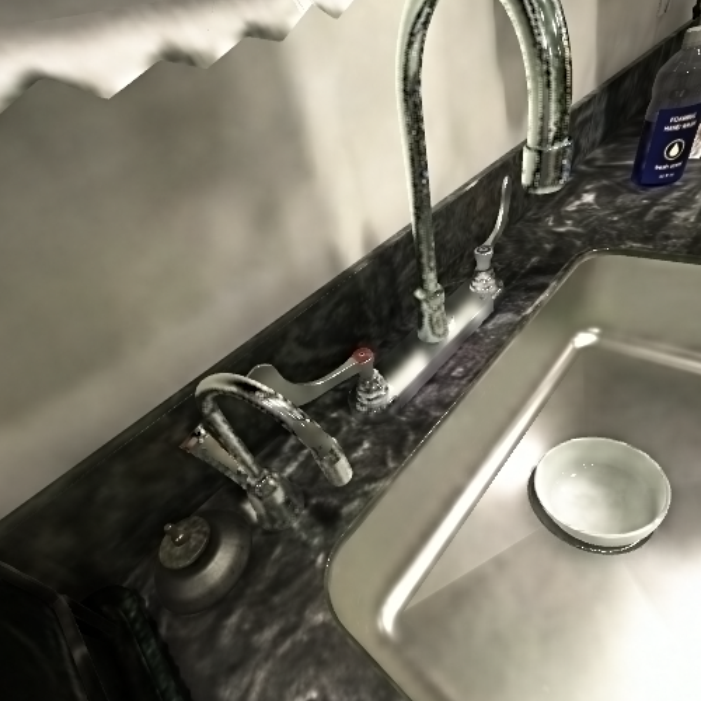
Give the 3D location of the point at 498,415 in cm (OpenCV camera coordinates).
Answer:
(18.6, 8.4, 46.6)

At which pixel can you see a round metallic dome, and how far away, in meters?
(195, 562), 0.267 meters

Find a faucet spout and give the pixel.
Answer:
(527, 2)

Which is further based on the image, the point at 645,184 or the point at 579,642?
the point at 645,184

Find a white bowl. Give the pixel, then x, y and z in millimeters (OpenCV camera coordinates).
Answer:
[586, 504], at (263, 172, 406)

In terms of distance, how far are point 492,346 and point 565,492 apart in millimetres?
194

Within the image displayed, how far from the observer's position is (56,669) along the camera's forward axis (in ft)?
0.606

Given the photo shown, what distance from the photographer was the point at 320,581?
0.845 ft

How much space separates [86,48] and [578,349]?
616 millimetres

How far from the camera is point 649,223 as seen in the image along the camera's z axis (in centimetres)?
50.9

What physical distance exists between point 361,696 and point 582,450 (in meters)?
0.353

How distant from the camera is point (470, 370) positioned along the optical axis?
0.380 m

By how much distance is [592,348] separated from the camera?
0.552 m

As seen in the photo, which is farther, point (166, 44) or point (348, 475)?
point (348, 475)

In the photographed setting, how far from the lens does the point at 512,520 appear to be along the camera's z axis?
39.6 cm

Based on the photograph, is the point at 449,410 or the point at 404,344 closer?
the point at 449,410

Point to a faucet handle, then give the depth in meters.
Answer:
[288, 387], 0.301 meters

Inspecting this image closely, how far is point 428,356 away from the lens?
0.383 metres

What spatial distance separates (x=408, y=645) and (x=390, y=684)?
14.9 centimetres

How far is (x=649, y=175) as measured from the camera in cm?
57.1

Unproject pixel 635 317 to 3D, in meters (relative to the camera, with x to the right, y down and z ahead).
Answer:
(0.392, -0.042, 0.517)
